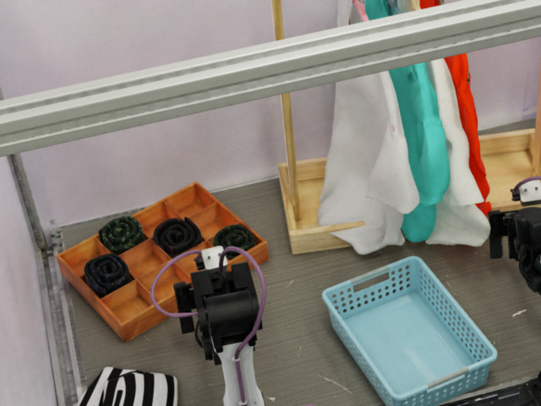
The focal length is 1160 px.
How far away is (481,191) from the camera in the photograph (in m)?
2.174

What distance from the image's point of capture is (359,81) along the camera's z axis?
7.122ft

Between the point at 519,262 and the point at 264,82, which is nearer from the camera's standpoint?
the point at 264,82

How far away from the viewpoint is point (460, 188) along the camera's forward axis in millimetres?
2074

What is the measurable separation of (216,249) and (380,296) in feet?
1.210

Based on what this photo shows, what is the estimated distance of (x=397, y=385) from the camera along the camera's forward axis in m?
2.093

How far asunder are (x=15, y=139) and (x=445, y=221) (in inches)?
51.14

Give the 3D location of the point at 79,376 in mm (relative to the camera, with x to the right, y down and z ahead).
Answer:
(-363, 330, 2213)

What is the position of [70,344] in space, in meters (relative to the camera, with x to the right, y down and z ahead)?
(-0.391, 0.276, 2.268)

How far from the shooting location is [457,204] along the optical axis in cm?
209.1

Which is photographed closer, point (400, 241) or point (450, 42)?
point (450, 42)

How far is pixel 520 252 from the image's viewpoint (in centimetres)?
205.6

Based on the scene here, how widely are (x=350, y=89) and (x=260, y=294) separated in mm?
443

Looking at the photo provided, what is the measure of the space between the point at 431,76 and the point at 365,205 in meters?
0.370

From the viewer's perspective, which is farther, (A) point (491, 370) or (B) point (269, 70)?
(A) point (491, 370)

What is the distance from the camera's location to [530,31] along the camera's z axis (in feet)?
3.933

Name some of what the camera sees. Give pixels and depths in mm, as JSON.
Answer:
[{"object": "light blue plastic basket", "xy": [443, 362], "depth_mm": 2126}]

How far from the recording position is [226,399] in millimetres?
1865
